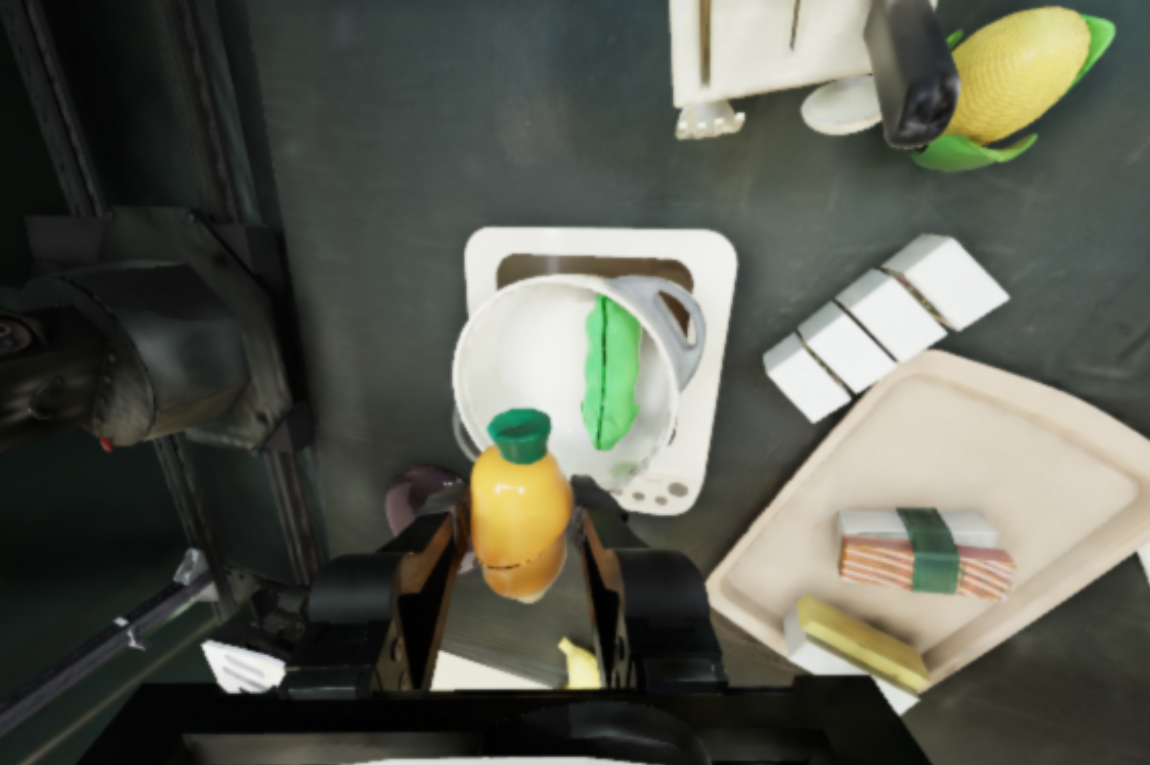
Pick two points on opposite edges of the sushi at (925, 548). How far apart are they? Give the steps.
True size ≈ 4.9 cm
Endpoints: (921, 592), (930, 507)
Size in the image = √((930 - 921)² + (592 - 507)²) = 85 px
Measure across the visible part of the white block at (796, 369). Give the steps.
True size ≈ 4.9 cm
Endpoints: (774, 345), (834, 410)
Size in the image = √((834 - 774)² + (410 - 345)²) = 88 px
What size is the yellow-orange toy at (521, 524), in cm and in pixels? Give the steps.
True size ≈ 7.0 cm
Endpoints: (521, 409), (521, 600)
Size in the image = 600 - 409 = 191 px
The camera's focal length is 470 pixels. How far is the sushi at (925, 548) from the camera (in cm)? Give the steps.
Depth = focal length · true size / size in the image = 470 · 4.9 / 85 = 27.1 cm
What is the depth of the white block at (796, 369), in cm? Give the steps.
Depth = focal length · true size / size in the image = 470 · 4.9 / 88 = 26.2 cm
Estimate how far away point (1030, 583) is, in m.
0.27
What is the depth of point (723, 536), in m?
0.33
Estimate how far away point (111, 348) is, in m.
0.31
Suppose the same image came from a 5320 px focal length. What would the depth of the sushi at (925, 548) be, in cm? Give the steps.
Depth = focal length · true size / size in the image = 5320 · 4.9 / 85 = 306.7 cm
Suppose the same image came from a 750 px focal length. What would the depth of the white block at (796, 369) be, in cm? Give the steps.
Depth = focal length · true size / size in the image = 750 · 4.9 / 88 = 41.8 cm
